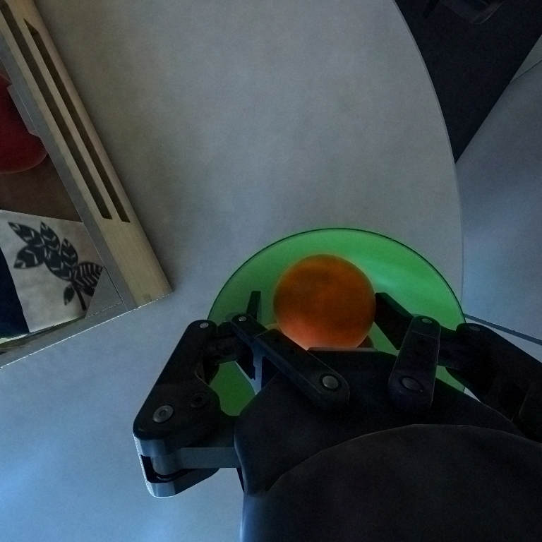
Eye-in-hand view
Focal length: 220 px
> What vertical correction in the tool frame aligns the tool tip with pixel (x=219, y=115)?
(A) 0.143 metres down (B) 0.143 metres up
B
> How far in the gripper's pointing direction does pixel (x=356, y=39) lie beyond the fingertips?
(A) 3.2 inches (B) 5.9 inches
A
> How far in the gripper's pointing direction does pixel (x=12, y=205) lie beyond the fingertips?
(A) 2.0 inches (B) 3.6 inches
A
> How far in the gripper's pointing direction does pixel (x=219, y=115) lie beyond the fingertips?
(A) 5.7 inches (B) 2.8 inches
B
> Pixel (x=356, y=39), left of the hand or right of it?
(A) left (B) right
B
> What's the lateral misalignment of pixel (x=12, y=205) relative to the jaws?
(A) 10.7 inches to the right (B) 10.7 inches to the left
B
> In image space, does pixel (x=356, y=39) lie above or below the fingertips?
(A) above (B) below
A
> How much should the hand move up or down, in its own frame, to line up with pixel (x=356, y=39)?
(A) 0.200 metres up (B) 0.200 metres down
A
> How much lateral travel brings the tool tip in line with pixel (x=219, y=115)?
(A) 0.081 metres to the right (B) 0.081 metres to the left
B
